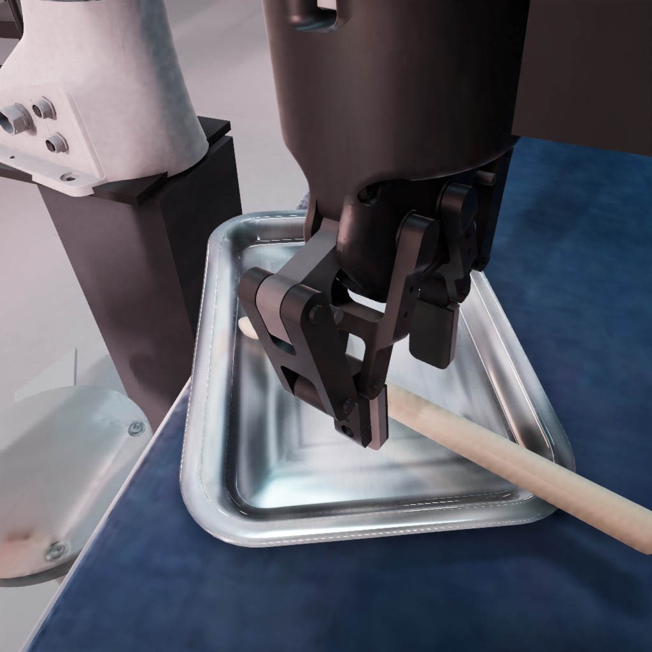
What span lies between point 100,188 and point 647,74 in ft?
1.474

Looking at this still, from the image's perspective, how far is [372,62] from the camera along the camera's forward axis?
116mm

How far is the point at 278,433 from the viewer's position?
0.882ft

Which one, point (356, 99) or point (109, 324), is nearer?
point (356, 99)

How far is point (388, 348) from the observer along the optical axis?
0.183 m

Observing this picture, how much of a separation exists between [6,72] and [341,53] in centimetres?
45.3

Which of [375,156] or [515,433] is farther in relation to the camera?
[515,433]

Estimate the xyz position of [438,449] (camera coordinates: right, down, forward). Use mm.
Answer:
(58, 64, 262)

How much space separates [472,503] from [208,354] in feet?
0.517

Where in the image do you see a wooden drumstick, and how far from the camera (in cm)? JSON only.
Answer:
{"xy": [617, 510], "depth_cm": 20.3}

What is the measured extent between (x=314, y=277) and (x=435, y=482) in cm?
15.0

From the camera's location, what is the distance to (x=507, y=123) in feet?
0.433

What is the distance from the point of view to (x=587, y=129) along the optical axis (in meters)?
0.086

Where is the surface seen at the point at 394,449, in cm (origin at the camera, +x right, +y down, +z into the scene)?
(3.5, 6.4, 26.2)

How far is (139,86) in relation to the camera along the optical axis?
1.386 feet

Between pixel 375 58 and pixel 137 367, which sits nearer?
pixel 375 58

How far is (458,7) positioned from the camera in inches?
4.26

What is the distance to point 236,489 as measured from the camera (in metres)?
0.246
